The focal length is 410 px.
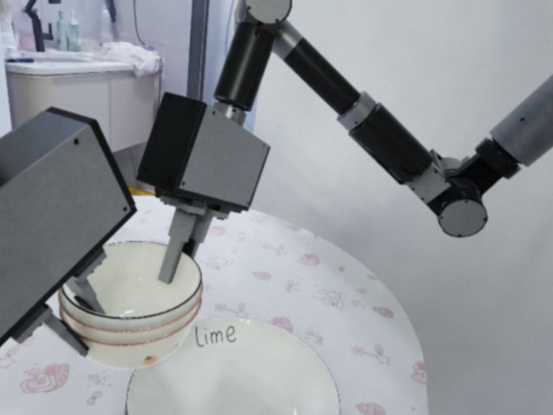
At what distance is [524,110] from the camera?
1.620ft

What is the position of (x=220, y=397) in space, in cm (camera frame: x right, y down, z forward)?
(-5.7, 19.3, 41.4)

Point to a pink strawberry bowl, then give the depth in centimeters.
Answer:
(135, 350), 33.1 centimeters

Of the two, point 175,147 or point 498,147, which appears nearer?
point 175,147

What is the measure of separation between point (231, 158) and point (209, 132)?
0.05 meters

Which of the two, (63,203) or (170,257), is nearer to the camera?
(63,203)

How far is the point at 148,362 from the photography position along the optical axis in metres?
0.35

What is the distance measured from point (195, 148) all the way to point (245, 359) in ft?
0.82

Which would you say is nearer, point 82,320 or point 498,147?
point 82,320

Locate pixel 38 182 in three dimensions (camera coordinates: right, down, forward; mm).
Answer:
(-135, -15, 231)

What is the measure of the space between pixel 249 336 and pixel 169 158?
24.0cm

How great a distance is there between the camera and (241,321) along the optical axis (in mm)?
485

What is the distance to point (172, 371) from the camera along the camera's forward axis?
1.395 feet

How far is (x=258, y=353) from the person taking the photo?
46.8 centimetres

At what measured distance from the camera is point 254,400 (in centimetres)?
41.7

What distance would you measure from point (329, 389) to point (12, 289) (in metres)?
0.31

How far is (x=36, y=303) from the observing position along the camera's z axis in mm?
254

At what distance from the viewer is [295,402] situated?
41.8 cm
